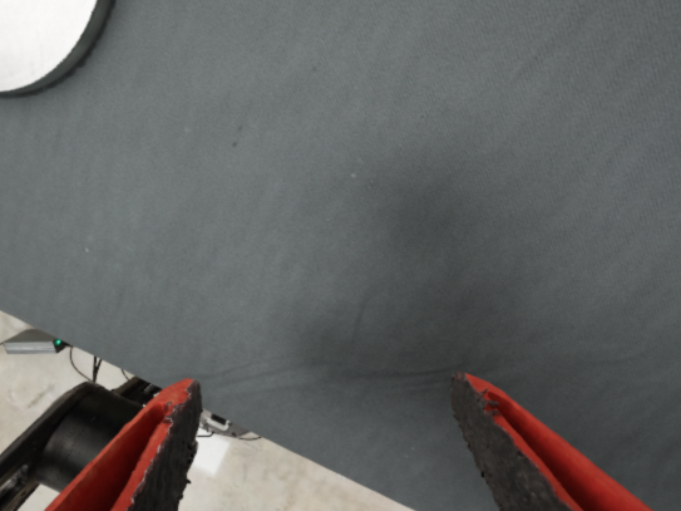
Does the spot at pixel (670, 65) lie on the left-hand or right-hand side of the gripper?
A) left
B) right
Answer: B)
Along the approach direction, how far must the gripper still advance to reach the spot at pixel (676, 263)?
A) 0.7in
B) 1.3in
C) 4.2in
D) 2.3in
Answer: D)
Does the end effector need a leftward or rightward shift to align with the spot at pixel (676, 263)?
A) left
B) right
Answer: B)
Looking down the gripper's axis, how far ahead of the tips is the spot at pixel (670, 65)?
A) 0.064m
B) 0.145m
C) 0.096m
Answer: A)
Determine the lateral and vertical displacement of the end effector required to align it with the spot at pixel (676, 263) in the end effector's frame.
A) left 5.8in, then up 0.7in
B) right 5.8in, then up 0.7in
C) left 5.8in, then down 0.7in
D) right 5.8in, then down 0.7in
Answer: B)
